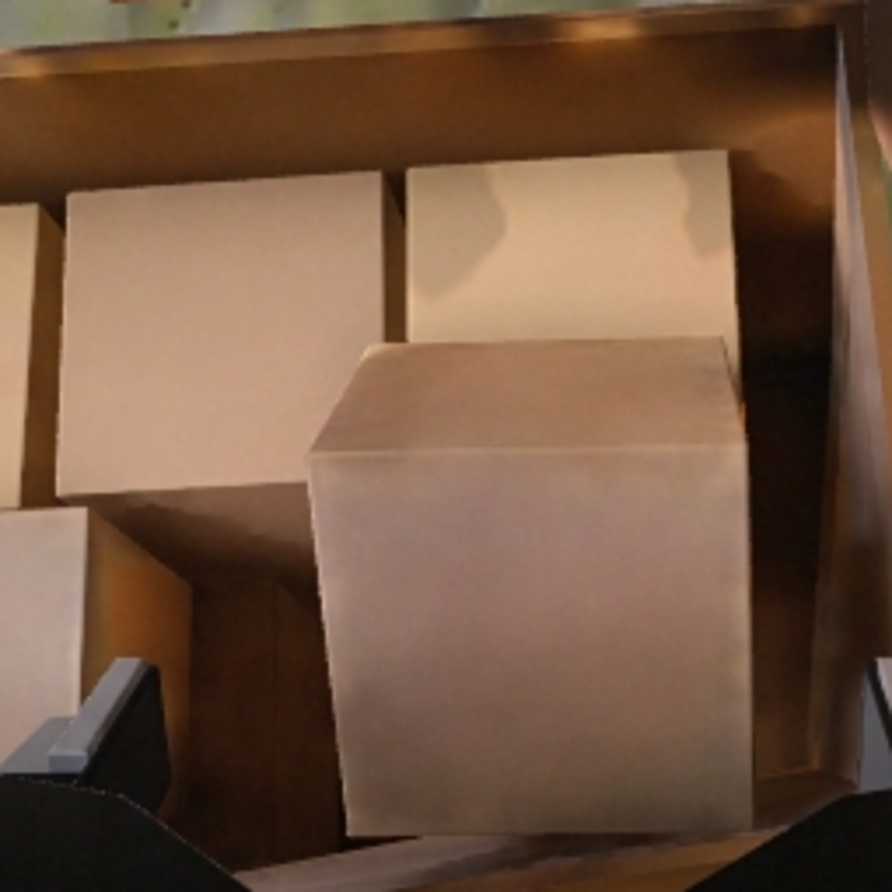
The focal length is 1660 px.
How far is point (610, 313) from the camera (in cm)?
27.9
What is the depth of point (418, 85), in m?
0.265
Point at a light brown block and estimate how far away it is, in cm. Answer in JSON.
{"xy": [533, 522], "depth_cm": 21.6}
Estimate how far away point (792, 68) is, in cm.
26.4
